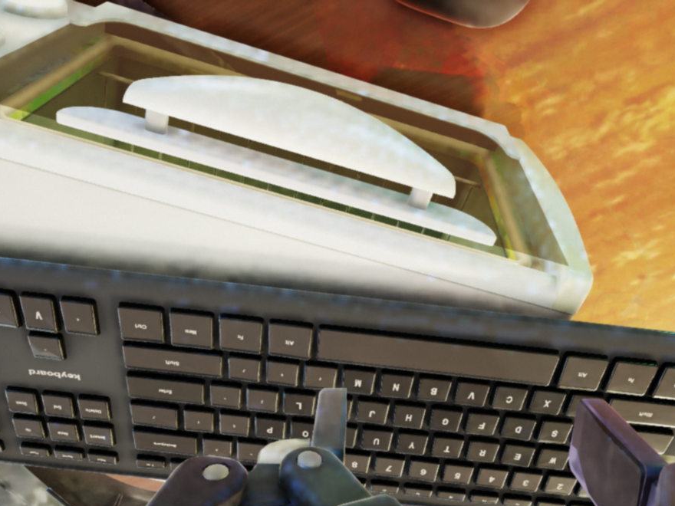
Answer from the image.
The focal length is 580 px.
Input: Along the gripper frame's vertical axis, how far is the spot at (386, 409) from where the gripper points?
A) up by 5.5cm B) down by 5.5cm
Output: B)
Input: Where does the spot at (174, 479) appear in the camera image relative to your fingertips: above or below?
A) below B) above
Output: A)
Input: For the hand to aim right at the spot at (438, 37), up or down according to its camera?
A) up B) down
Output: A)
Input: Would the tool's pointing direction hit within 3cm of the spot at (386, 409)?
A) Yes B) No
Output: B)
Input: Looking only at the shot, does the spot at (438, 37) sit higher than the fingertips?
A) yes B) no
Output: A)
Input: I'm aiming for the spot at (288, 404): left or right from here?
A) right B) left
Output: B)
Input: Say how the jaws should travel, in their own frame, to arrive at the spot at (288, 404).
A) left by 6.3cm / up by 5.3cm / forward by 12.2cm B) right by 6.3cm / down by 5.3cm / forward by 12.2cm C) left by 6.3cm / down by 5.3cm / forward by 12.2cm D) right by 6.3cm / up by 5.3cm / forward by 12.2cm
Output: C)
